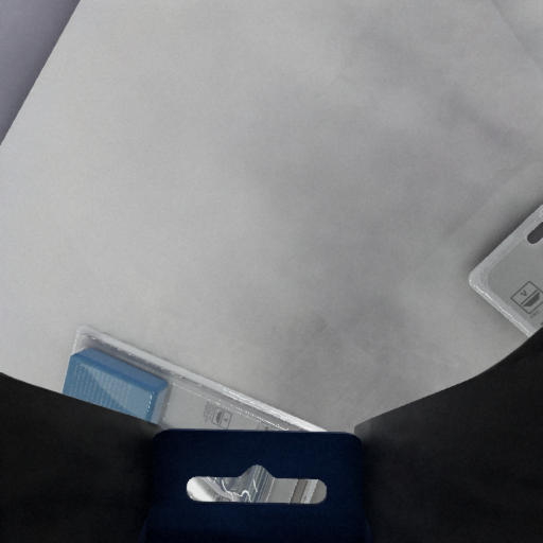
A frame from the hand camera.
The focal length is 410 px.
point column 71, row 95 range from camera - 28.7 cm
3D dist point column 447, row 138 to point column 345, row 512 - 20.3 cm
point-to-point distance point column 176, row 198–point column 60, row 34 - 15.0 cm
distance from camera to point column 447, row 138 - 22.8 cm
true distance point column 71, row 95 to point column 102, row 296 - 14.1 cm
